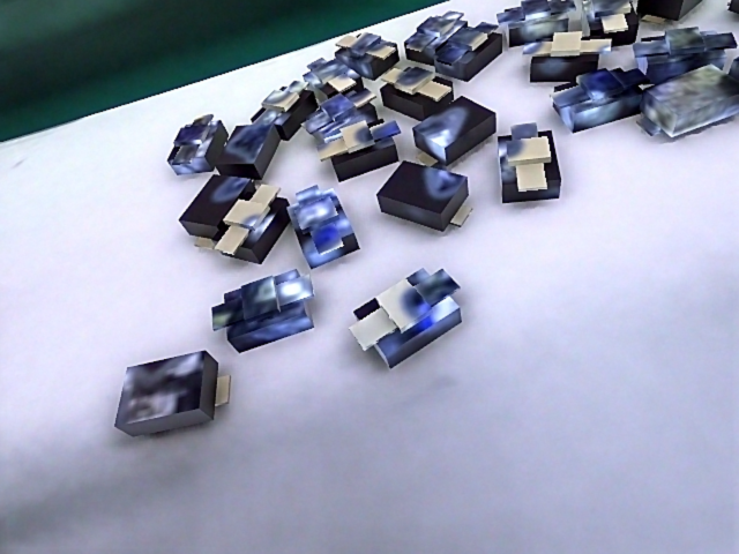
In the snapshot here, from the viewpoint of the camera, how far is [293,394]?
0.147 m

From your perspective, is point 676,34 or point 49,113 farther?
point 49,113

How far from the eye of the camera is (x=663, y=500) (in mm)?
110

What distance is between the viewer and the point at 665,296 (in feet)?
0.456

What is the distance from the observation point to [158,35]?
1.221 ft

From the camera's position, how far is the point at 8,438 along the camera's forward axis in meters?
0.160

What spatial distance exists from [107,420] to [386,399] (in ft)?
0.295

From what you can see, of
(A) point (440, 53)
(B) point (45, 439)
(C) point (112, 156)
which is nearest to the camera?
(B) point (45, 439)

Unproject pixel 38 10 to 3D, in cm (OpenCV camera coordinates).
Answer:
(-31.9, -25.7, 47.2)

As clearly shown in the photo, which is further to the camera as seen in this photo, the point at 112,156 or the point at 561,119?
the point at 112,156

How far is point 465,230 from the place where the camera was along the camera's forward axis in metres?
0.170

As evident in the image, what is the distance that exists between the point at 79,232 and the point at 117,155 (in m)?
0.053

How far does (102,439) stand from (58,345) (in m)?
0.049

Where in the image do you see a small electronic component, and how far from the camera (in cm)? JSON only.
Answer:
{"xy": [293, 107], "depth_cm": 22.4}

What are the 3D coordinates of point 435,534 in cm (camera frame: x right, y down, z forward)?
(1.6, 6.1, 11.6)

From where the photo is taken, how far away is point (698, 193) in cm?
15.8

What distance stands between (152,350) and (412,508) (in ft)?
0.338

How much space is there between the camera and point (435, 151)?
0.187 metres
